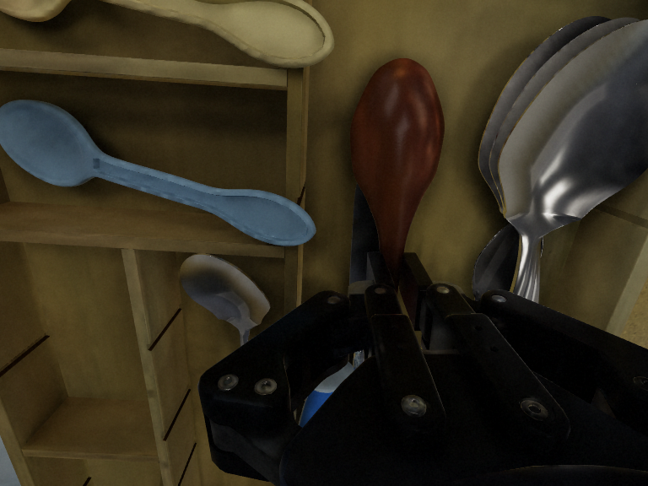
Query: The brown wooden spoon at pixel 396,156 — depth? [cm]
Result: 14.4 cm
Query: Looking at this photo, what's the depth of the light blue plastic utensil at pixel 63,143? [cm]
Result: 15.0 cm
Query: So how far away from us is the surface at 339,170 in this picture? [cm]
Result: 15.9 cm
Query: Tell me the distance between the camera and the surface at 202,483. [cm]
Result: 24.4 cm
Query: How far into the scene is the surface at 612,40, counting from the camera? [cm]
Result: 10.8 cm
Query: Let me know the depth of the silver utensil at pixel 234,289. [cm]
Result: 16.2 cm
